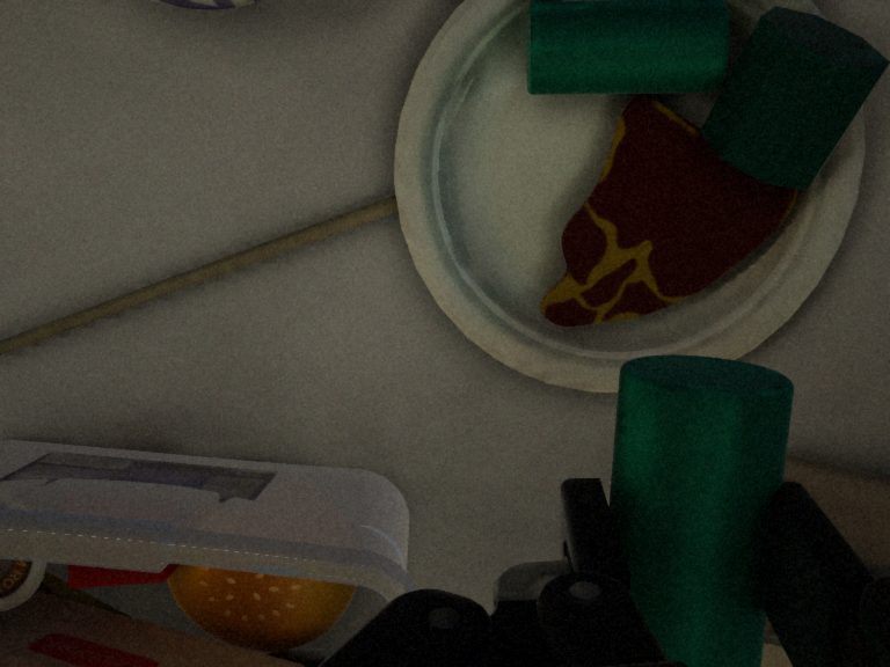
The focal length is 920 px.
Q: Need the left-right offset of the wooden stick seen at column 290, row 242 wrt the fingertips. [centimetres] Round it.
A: 10 cm left
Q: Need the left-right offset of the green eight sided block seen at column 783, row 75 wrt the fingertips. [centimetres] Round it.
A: 5 cm right
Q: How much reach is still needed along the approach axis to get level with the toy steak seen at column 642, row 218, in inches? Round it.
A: 6 in
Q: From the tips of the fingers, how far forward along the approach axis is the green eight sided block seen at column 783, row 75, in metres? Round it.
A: 0.12 m
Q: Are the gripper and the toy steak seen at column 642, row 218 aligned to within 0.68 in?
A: No
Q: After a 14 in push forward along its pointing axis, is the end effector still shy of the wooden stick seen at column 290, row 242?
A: No
